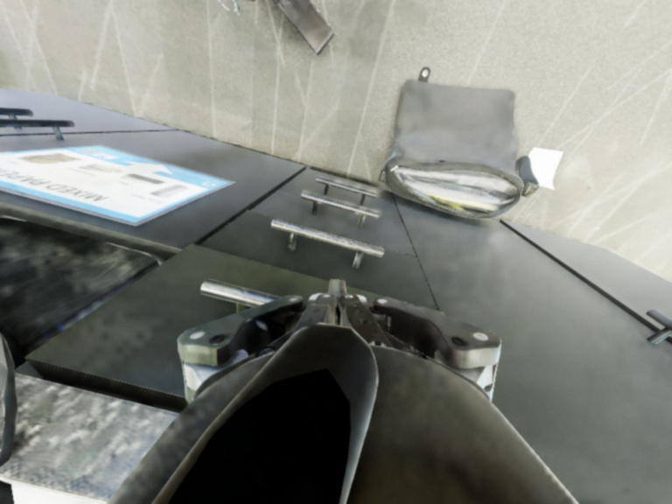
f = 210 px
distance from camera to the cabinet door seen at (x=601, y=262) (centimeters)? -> 60.0 centimeters
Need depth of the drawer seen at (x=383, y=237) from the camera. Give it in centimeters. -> 41.3 centimeters
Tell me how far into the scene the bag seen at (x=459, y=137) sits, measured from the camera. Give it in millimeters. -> 676 millimeters
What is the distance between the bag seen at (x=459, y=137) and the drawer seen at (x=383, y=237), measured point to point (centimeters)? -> 52.1 centimeters
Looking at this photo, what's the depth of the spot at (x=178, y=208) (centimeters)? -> 31.5 centimeters
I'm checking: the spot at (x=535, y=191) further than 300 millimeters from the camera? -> yep
